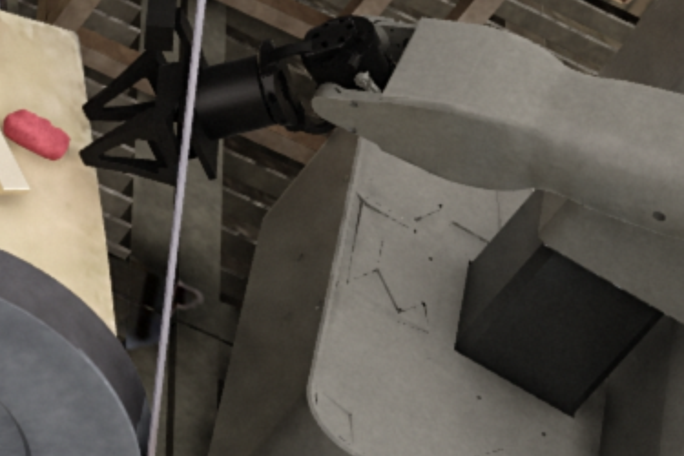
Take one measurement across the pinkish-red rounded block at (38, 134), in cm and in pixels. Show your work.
Physical size ≈ 5.5 cm
Edge pixels: (5, 118), (67, 149)
Size in pixels = √((67 − 5)² + (149 − 118)²) = 69 px
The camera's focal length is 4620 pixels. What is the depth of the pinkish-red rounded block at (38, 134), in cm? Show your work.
Depth = focal length × physical size ÷ size in pixels = 4620 × 5.5 ÷ 69 = 368.3 cm
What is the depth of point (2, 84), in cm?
364.0
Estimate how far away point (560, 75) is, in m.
3.487
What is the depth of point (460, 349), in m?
3.920
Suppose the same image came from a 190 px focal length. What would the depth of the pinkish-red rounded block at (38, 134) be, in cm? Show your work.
Depth = focal length × physical size ÷ size in pixels = 190 × 5.5 ÷ 69 = 15.1 cm
